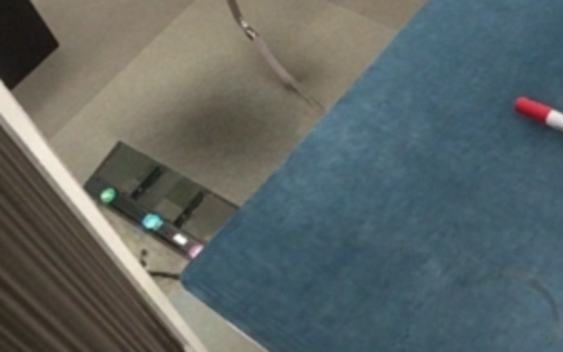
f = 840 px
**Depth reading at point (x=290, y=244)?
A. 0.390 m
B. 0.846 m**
B

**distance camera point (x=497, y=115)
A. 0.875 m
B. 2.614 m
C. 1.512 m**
A

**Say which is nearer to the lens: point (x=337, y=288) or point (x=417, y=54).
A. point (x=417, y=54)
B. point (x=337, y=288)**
B

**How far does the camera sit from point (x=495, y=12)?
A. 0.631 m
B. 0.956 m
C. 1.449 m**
B

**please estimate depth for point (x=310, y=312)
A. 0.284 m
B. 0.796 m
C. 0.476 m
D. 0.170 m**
B

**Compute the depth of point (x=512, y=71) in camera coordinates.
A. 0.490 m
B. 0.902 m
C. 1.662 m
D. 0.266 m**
B

